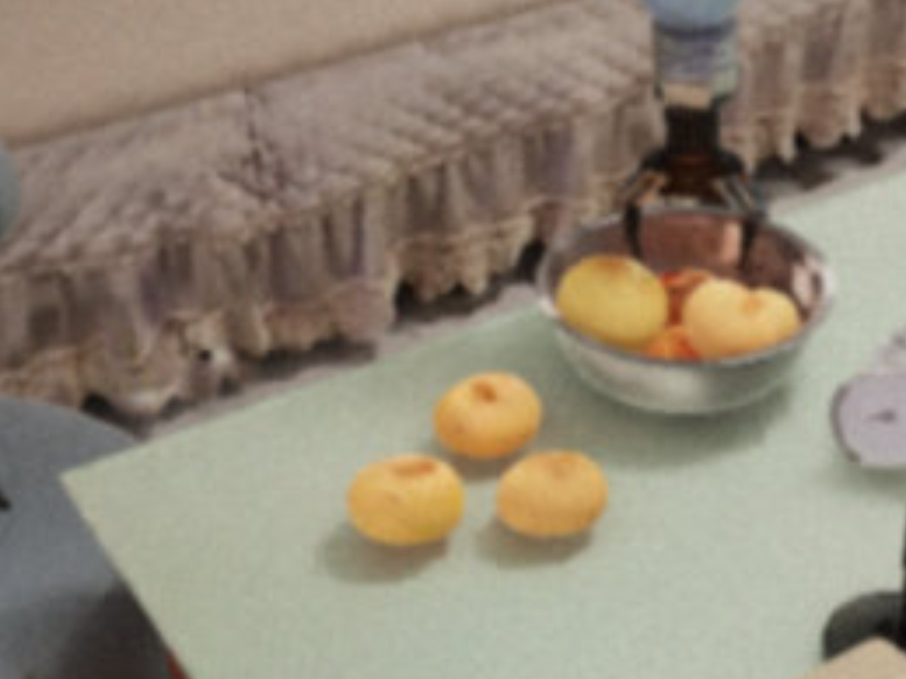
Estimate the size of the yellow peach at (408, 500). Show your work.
Actual size ~ 9.2 cm
Endpoints: (347, 500), (465, 500)
Apparent size = 465 - 347 = 118 px
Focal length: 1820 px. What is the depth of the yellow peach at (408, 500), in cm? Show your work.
Depth = focal length * actual size / apparent size = 1820 * 9.2 / 118 = 141.9 cm
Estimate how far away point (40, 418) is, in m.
1.814
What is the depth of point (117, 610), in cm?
161.3
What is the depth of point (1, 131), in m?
1.966
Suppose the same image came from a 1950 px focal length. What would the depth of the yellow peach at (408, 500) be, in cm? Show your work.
Depth = focal length * actual size / apparent size = 1950 * 9.2 / 118 = 152.0 cm
